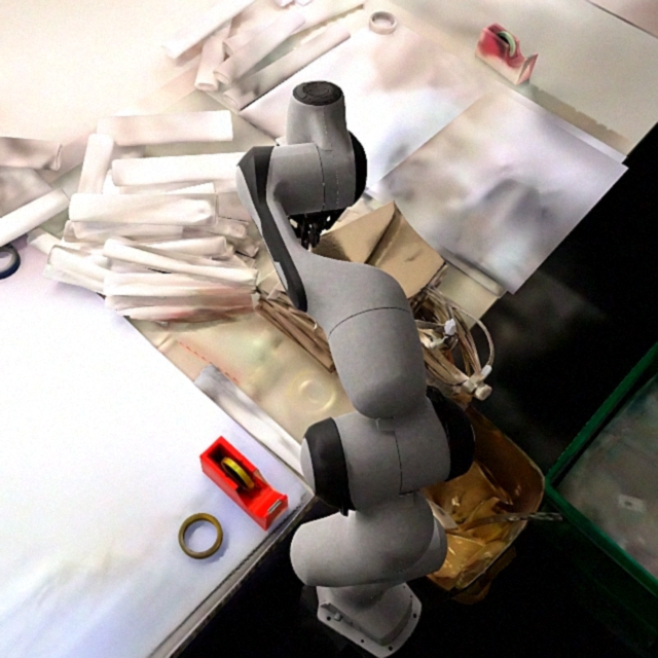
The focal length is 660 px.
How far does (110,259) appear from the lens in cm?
163.2

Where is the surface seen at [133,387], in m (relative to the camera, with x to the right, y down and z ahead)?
(-0.462, 0.137, 1.567)

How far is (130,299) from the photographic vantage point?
1607 millimetres

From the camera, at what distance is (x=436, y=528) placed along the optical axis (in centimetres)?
106.5

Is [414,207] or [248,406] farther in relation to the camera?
[414,207]

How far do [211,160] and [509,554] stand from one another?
1.234 meters

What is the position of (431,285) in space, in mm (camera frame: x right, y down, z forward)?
(247, -106, 1606)

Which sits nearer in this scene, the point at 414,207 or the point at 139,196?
the point at 139,196

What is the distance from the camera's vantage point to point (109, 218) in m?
1.557

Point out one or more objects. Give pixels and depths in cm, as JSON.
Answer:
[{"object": "rolled white strip", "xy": [222, 167], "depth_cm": 171.0}, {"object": "red tape dispenser", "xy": [508, 57], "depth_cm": 219.4}]

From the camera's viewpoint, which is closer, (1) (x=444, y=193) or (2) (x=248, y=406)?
(2) (x=248, y=406)

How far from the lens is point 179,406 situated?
5.082 feet

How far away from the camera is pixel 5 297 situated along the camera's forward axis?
5.470 feet

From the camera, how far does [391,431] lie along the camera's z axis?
784 mm

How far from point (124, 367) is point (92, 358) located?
84 mm

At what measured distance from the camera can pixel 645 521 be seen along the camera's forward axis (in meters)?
1.871

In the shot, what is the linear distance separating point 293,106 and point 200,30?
1425mm

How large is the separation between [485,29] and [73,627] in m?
2.090
